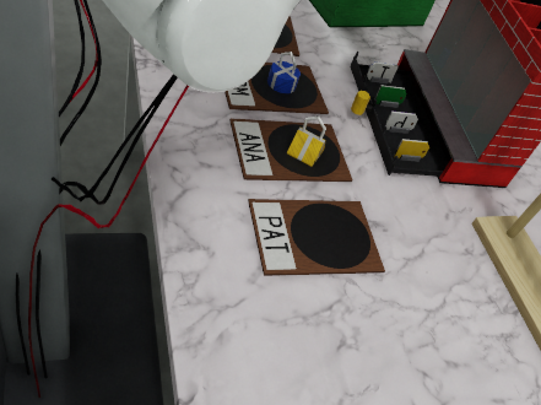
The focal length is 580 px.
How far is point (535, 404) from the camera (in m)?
0.67
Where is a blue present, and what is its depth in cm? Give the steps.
Location: (288, 77)
Endpoints: (278, 91), (291, 52)
Size in the image = sqrt((291 - 278)**2 + (91 - 52)**2) = 41 px
Real size ~ 6.1 cm
Distance from the camera = focal length * real size / size in the image = 580 * 6.1 / 41 = 86.3 cm
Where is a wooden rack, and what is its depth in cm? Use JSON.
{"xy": [519, 264], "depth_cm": 78.7}
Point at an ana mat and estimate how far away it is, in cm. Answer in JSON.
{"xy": [265, 156], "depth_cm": 79.5}
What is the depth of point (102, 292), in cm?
127.5
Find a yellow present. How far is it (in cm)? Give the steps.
Location: (308, 144)
Endpoints: (300, 160), (321, 119)
Size in the image = sqrt((321 - 300)**2 + (160 - 119)**2) = 46 px
Real size ~ 6.5 cm
Distance from the camera = focal length * real size / size in the image = 580 * 6.5 / 46 = 82.0 cm
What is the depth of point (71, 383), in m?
1.13
